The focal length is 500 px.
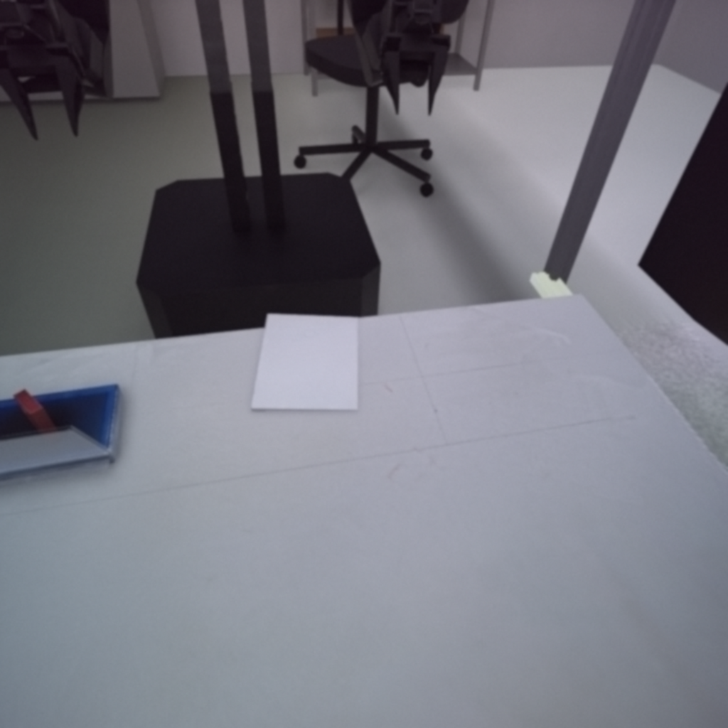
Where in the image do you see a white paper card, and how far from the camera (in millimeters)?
[315,368], 542 millimeters

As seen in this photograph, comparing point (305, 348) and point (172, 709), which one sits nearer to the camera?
point (172, 709)

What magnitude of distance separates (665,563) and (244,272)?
107.5 centimetres

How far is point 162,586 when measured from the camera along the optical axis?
37.9 centimetres

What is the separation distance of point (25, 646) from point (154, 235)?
3.908 feet

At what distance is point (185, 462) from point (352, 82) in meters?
1.673

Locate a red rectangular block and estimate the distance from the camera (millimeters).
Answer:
(43, 418), 424 millimeters

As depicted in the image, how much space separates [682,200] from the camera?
5.004 feet

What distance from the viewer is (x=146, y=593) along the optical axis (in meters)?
0.374

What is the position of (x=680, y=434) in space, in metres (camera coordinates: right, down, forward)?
(0.313, 0.070, 0.497)

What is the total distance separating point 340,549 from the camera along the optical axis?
40.3cm

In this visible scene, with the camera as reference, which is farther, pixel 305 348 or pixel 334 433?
pixel 305 348

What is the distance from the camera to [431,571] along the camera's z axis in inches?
15.48

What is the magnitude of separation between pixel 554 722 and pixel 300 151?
2217mm

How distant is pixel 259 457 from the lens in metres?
0.462

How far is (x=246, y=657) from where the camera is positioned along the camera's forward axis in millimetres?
347

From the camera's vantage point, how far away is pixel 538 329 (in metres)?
0.604

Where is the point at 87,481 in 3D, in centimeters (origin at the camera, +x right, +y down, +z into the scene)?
(-24.1, 10.3, 43.9)
